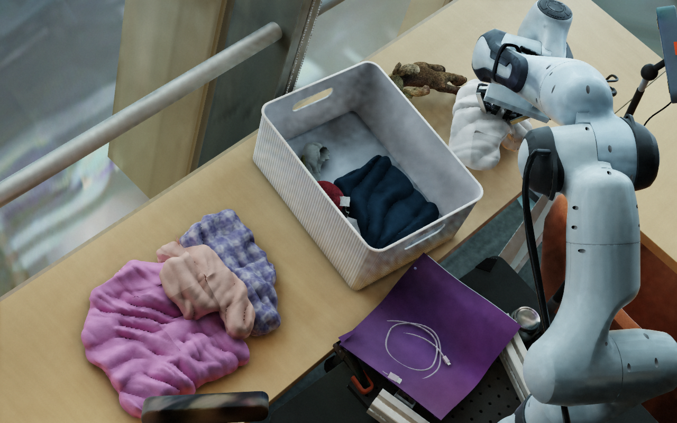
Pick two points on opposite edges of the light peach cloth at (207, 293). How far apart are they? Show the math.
True size ≈ 23.3 cm
Edges: (162, 245), (247, 336)
Size in pixels = √((247 - 162)² + (336 - 245)²) = 125 px
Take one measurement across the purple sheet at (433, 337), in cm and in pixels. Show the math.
True size ≈ 23.4 cm
Edges: (383, 299), (483, 375)
Size in pixels = √((483 - 383)² + (375 - 299)²) = 126 px
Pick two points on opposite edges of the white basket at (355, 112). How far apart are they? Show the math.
True size ≈ 40.9 cm
Edges: (300, 87), (427, 252)
Size in pixels = √((427 - 300)² + (252 - 87)²) = 208 px
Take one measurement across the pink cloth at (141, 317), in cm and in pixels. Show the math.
True size ≈ 25.7 cm
Edges: (113, 277), (195, 391)
Size in pixels = √((195 - 113)² + (391 - 277)²) = 140 px
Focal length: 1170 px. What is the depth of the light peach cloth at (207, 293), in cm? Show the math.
Distance = focal length · true size / size in pixels = 1170 · 23.3 / 125 = 218.1 cm
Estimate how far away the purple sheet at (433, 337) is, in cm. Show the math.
Distance = focal length · true size / size in pixels = 1170 · 23.4 / 126 = 217.3 cm
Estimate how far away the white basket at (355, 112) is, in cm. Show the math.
Distance = focal length · true size / size in pixels = 1170 · 40.9 / 208 = 230.1 cm
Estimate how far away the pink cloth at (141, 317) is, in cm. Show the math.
Distance = focal length · true size / size in pixels = 1170 · 25.7 / 140 = 214.8 cm
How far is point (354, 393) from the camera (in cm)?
210.1
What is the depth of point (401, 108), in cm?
235.3
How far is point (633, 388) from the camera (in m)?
1.746
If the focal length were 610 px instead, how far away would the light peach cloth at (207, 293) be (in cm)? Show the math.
Distance = focal length · true size / size in pixels = 610 · 23.3 / 125 = 113.7 cm
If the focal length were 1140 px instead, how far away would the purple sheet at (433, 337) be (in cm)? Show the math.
Distance = focal length · true size / size in pixels = 1140 · 23.4 / 126 = 211.7 cm
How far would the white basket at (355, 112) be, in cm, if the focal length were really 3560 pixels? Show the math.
Distance = focal length · true size / size in pixels = 3560 · 40.9 / 208 = 700.0 cm
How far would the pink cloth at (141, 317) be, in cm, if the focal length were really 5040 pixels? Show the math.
Distance = focal length · true size / size in pixels = 5040 · 25.7 / 140 = 925.2 cm
